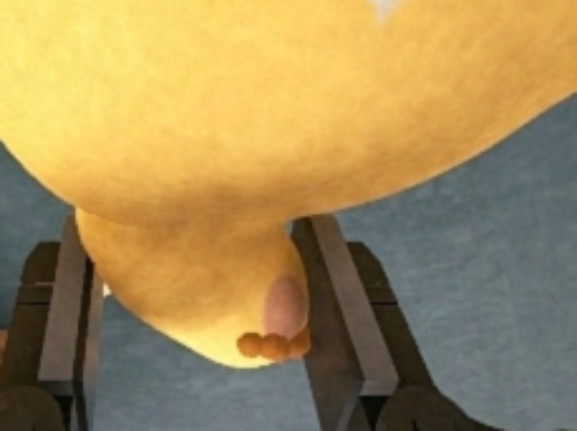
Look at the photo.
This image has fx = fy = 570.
Give the range difference of the point at column 422, row 268 relative to the point at column 107, row 243. I need it in cm. By about 25.1 cm.
Give the range difference of the point at column 414, row 301 relative to the point at column 285, row 344. I need it in cm. By about 25.2 cm.
Give the range difference of the point at column 490, row 283 relative to the point at column 167, row 91. I need it in cm. By about 30.8 cm.
More than 20 cm between the camera and the point at column 502, row 238? (yes/no) yes
Please give distance of the point at column 422, row 268 from the point at column 502, row 238. I need it in cm. ~4.2 cm
I'd like to know the distance between the point at column 490, row 283 and the point at column 414, row 301. I need it in cm. Estimated: 4.0 cm.
